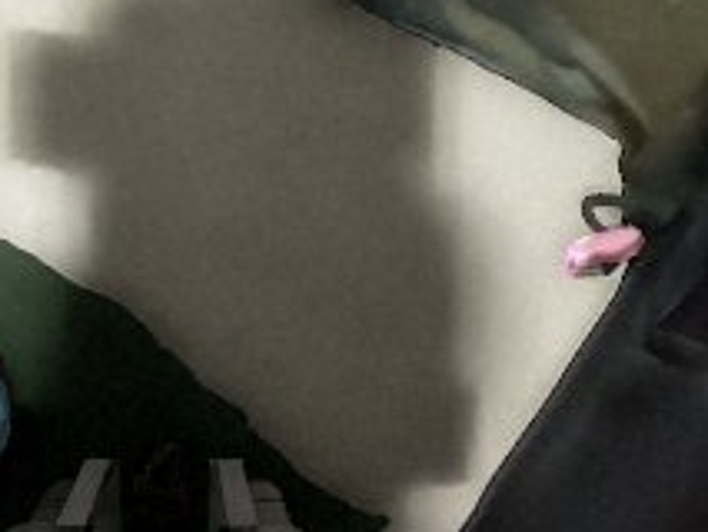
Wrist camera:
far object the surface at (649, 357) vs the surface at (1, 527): The surface at (649, 357).
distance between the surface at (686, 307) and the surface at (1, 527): 17.8 cm.
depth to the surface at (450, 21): 16.3 cm.
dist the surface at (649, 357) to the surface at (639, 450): 2.4 cm.
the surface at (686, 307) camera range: 17.5 cm.
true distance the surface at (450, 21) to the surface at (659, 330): 9.3 cm.
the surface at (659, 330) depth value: 18.0 cm.
